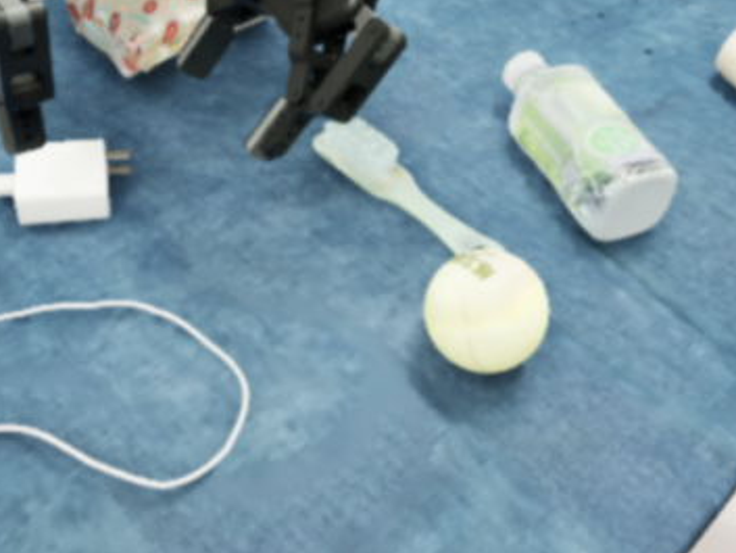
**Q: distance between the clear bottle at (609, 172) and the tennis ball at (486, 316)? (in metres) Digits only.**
0.153

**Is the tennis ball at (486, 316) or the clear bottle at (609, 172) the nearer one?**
tennis ball

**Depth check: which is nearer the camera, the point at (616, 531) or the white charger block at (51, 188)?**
point at (616, 531)

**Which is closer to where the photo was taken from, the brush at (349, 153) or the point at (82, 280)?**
point at (82, 280)

